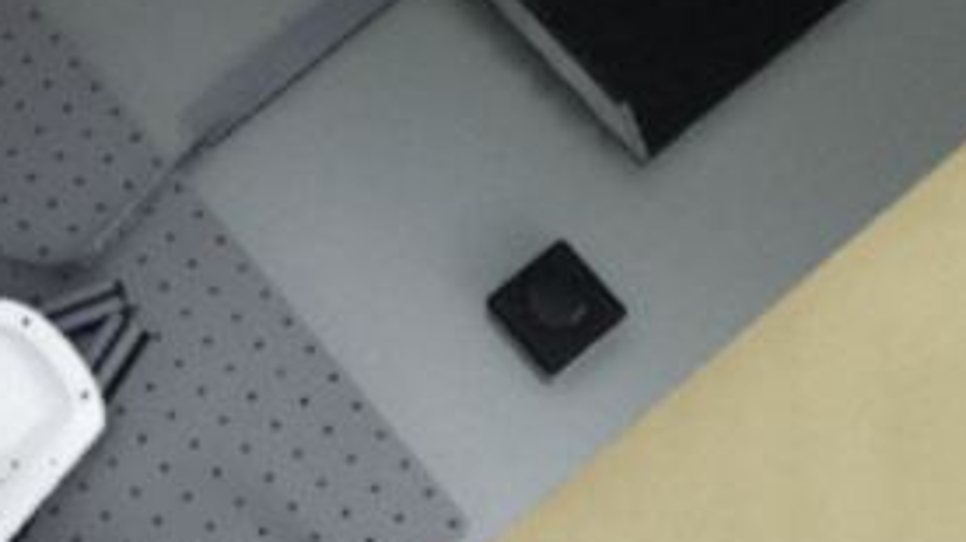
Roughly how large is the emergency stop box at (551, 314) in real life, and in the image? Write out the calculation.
True span ≈ 8.7 cm
Edge pixels: (511, 349), (596, 276)
Span in the image = √((596 - 511)² + (349 - 276)²) = 112 px
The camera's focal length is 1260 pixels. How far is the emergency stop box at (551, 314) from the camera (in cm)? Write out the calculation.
Depth = focal length · true span / span in the image = 1260 · 8.7 / 112 = 97.9 cm
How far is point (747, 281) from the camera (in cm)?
101.5
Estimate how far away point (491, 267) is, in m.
1.034
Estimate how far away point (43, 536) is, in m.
1.003
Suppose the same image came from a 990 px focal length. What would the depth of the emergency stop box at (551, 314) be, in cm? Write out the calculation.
Depth = focal length · true span / span in the image = 990 · 8.7 / 112 = 76.9 cm
